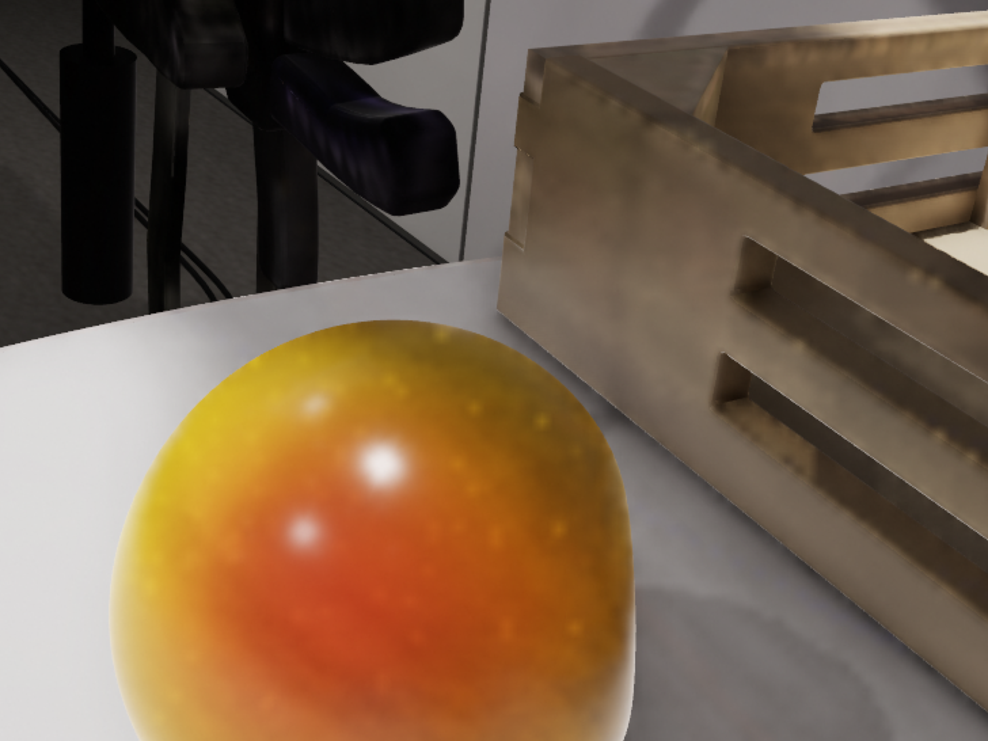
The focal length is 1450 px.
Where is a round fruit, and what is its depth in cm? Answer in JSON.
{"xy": [386, 574], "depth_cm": 12.5}
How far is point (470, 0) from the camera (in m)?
1.817
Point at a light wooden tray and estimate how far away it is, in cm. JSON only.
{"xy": [918, 403], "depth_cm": 20.0}
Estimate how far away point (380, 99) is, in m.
0.387
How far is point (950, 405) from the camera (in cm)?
20.1
